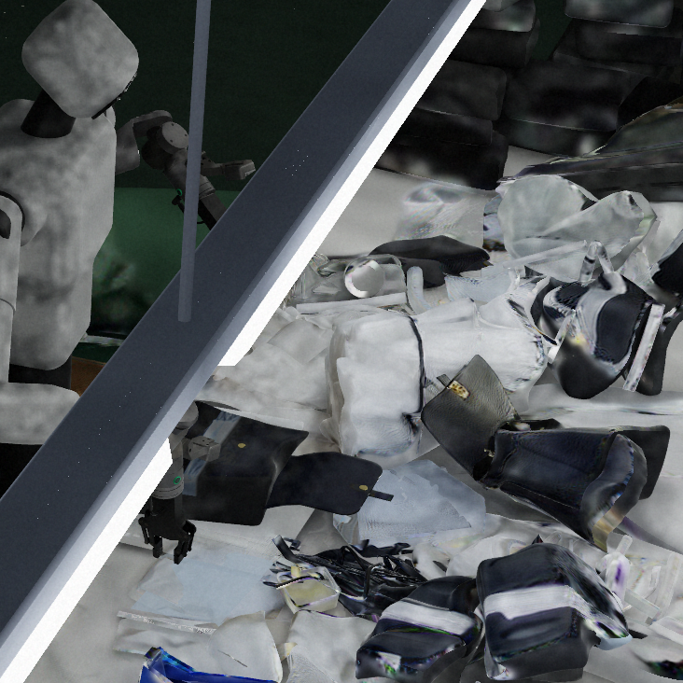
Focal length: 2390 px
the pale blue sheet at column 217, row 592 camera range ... 12 ft.
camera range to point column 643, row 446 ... 13 ft.
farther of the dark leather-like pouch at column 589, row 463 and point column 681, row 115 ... Point column 681, row 115.
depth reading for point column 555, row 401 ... 14 ft.
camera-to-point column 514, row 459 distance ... 13 ft.
